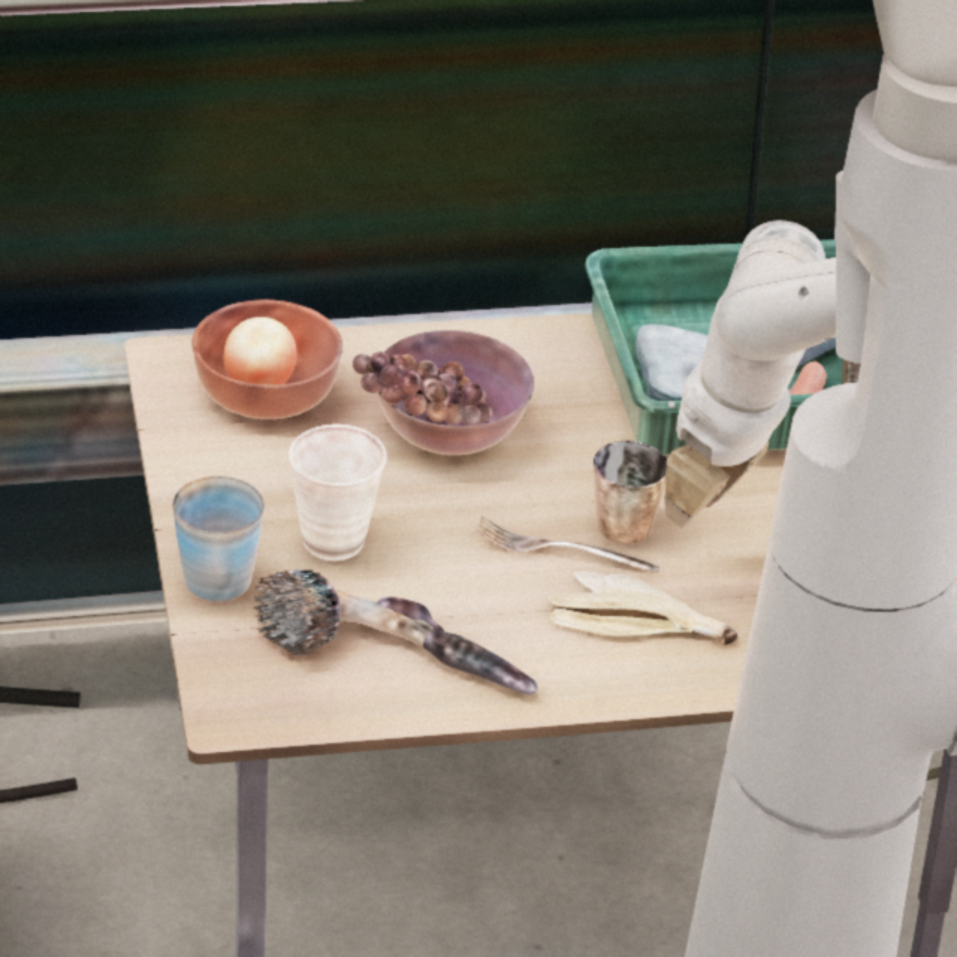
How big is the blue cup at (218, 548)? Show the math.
Actual size: about 11.3 cm
Edges: (218, 475), (218, 600)
Apparent size = 600 - 475 = 125 px
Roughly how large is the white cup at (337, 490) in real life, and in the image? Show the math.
Actual size: about 12.5 cm
Edges: (337, 424), (337, 560)
Apparent size = 560 - 424 = 136 px
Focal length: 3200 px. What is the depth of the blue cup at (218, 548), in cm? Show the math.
Depth = focal length * actual size / apparent size = 3200 * 11.3 / 125 = 289.3 cm
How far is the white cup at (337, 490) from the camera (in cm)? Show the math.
Depth = focal length * actual size / apparent size = 3200 * 12.5 / 136 = 294.1 cm
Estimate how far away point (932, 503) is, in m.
2.251
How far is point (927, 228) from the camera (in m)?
2.115
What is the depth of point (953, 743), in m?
2.392
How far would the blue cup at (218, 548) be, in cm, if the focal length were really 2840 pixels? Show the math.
Depth = focal length * actual size / apparent size = 2840 * 11.3 / 125 = 256.7 cm
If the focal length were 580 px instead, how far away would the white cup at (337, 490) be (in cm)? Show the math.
Depth = focal length * actual size / apparent size = 580 * 12.5 / 136 = 53.3 cm
